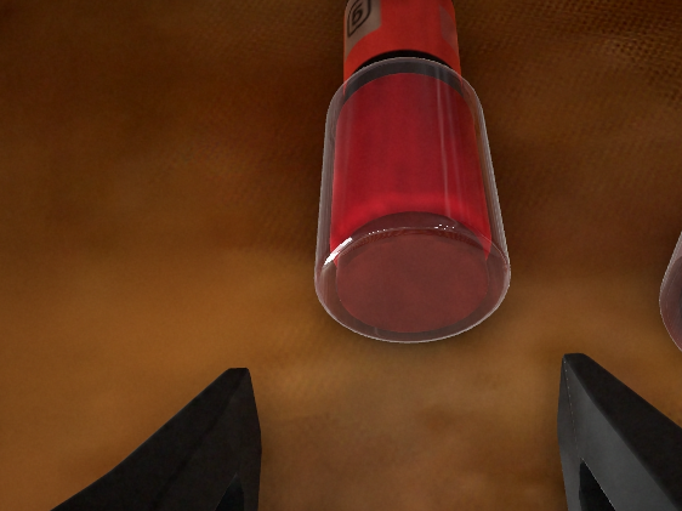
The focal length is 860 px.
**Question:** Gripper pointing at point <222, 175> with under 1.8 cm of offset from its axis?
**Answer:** Nope.

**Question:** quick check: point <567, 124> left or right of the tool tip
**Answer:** Right.

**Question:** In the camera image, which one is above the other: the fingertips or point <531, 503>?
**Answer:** The fingertips.

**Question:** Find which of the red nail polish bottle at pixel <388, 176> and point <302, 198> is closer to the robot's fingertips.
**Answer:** The red nail polish bottle at pixel <388, 176>.

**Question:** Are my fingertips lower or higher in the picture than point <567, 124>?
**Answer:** Lower.

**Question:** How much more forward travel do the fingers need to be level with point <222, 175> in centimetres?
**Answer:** Roughly 6.1 cm.

